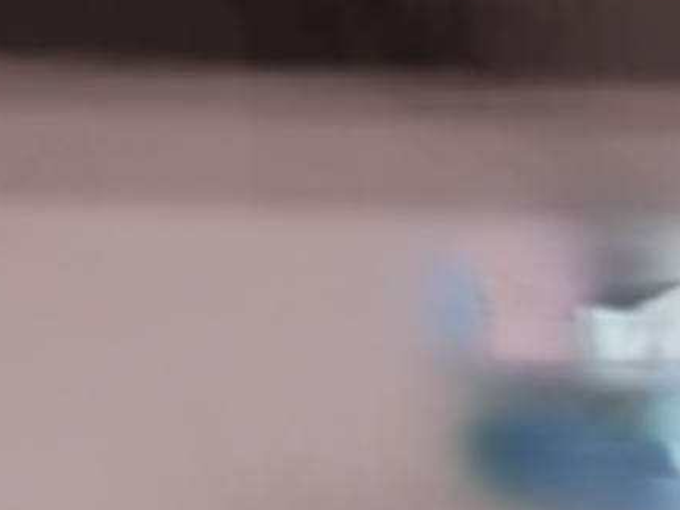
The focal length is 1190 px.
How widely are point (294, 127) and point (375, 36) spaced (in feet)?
0.38

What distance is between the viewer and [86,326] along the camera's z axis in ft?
2.83

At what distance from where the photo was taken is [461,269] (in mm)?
883

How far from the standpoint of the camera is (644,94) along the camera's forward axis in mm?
967

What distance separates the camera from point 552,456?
2.644 feet

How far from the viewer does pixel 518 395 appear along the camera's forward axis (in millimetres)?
830

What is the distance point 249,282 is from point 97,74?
0.23 metres

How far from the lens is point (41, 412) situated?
830 millimetres

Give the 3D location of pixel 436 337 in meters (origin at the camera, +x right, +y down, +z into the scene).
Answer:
(0.070, 0.059, 0.854)

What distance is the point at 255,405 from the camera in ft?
2.72

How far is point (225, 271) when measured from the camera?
0.89 metres

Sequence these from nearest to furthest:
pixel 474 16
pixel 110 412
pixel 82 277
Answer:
pixel 110 412
pixel 82 277
pixel 474 16

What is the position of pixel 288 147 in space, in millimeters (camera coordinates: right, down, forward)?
(-40, -84, 942)

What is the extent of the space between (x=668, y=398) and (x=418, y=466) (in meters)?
0.18

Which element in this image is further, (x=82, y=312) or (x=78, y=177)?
(x=78, y=177)

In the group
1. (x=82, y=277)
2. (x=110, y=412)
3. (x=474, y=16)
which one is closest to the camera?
(x=110, y=412)

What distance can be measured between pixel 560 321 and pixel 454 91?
0.734ft

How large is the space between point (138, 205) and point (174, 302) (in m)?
0.09

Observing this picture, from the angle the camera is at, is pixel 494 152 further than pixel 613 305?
Yes

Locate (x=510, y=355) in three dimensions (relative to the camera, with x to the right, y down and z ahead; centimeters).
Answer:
(12.2, 7.2, 84.6)

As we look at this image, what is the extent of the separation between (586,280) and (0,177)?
452 millimetres

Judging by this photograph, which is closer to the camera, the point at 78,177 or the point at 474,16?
the point at 78,177

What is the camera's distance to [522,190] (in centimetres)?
91.9
